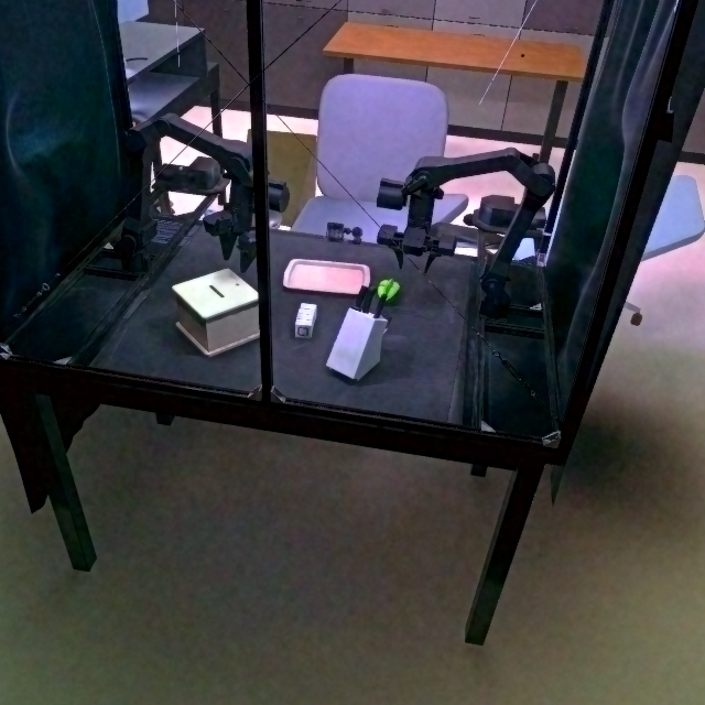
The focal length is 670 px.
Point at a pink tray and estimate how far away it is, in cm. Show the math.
Position in the image: (331, 279)
Edges: (284, 273), (370, 280)
Size in the image = √((370 − 284)² + (280 − 273)²) = 86 px
Real size ≈ 23.0 cm
Distance from the camera = focal length × real size ÷ size in the image = 670 × 23.0 ÷ 86 = 179.2 cm
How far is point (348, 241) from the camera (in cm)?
196.1
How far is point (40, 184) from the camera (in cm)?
162.6
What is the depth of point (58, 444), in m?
1.63
